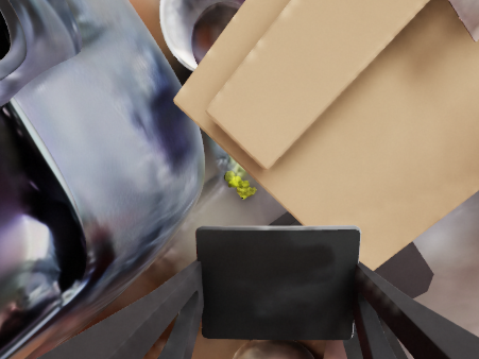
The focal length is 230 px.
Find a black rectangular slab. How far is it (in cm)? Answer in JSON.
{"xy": [262, 297], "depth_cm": 10.6}
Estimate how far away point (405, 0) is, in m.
0.181
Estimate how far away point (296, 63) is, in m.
0.197
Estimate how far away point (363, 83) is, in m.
0.225
